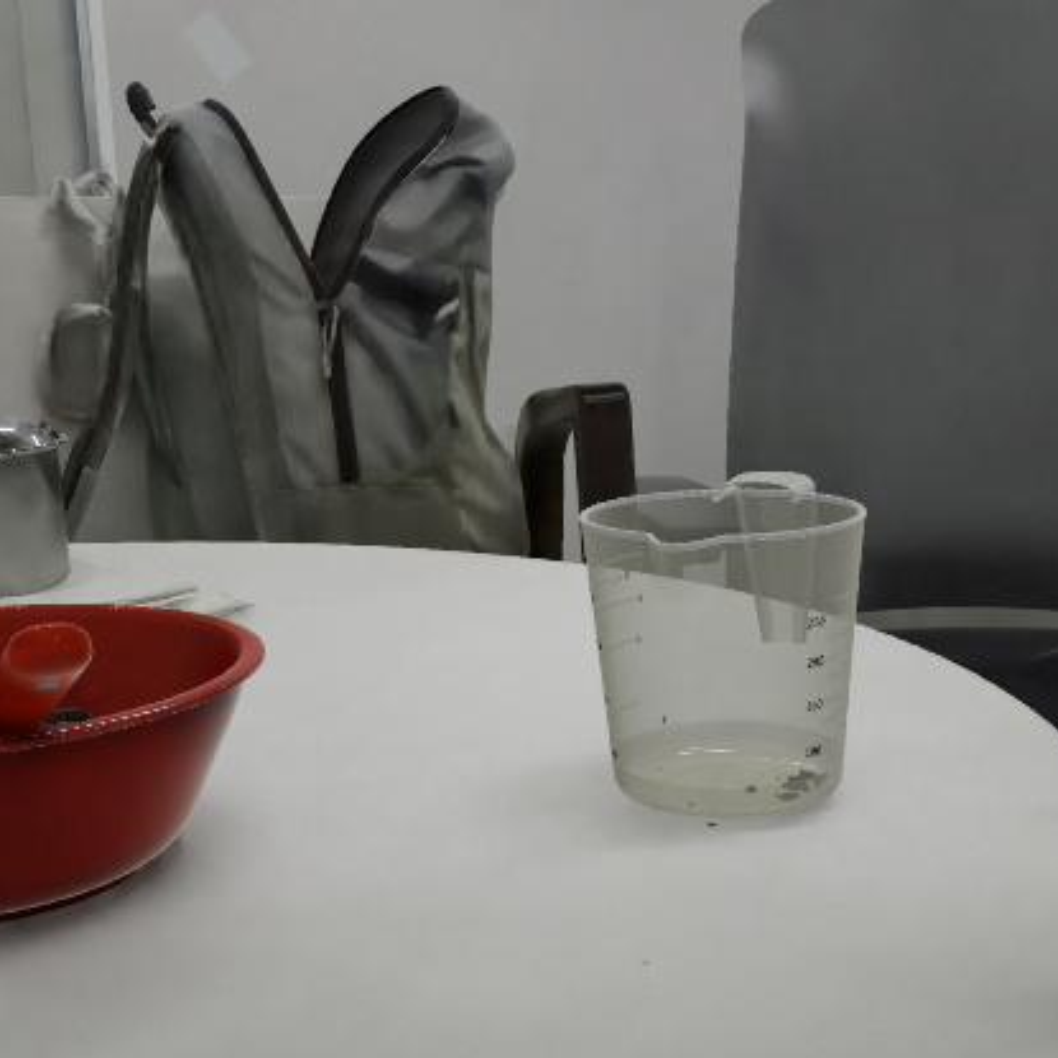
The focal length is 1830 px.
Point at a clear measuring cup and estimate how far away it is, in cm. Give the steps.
Pixel: (684, 602)
Endpoints: (599, 666), (853, 632)
Size in pixels = √((853 − 599)² + (666 − 632)²) = 256 px
Physical size ≈ 7.3 cm
Depth = focal length × physical size / size in pixels = 1830 × 7.3 / 256 = 52.2 cm
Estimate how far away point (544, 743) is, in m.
0.607
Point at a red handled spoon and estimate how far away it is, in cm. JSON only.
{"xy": [16, 689], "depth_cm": 39.7}
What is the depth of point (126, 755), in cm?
44.9
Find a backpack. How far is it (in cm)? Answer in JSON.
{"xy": [378, 304], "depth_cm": 127.3}
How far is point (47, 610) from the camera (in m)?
0.566
